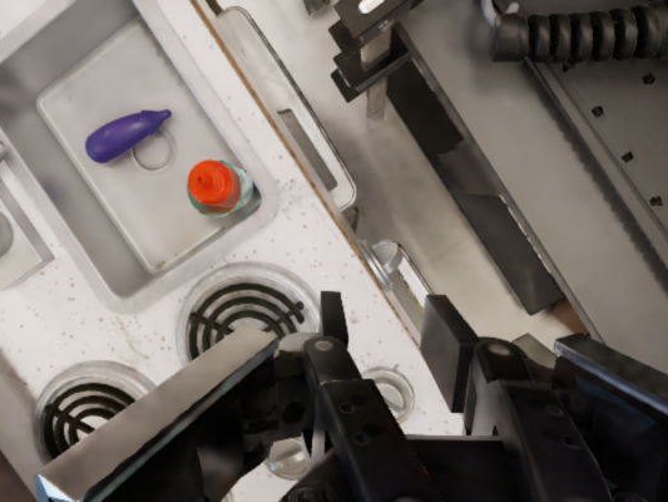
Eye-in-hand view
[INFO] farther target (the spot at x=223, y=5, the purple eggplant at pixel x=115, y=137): the spot at x=223, y=5
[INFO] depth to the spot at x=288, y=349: 132 millimeters
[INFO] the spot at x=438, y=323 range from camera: 154 millimeters
